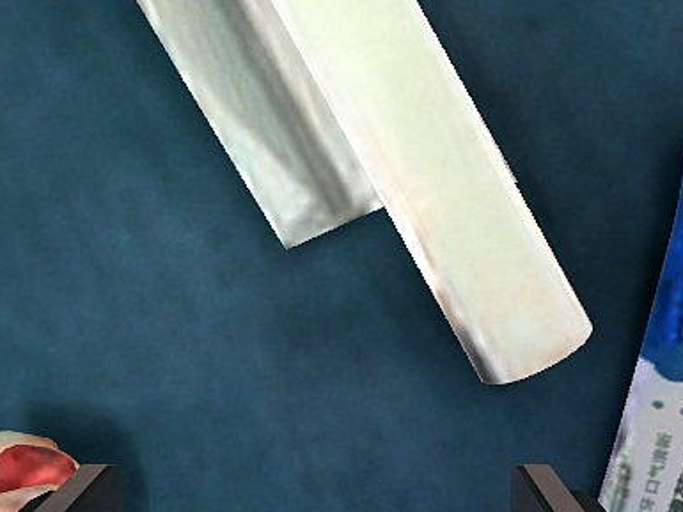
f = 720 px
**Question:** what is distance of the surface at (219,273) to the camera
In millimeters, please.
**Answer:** approximately 270 millimeters

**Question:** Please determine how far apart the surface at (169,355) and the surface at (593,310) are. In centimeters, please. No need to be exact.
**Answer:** approximately 16 centimeters

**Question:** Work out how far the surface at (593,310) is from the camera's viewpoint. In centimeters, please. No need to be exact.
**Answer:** approximately 27 centimeters

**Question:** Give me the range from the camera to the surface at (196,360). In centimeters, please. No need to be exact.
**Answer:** approximately 27 centimeters

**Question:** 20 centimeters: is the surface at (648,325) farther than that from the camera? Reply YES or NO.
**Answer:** YES

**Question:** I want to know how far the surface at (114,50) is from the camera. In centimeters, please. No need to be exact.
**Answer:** approximately 27 centimeters

